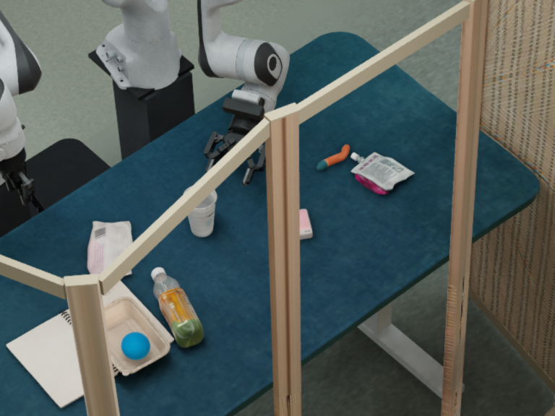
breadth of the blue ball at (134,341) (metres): 0.06
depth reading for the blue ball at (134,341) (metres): 4.22
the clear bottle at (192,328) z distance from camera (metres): 4.24
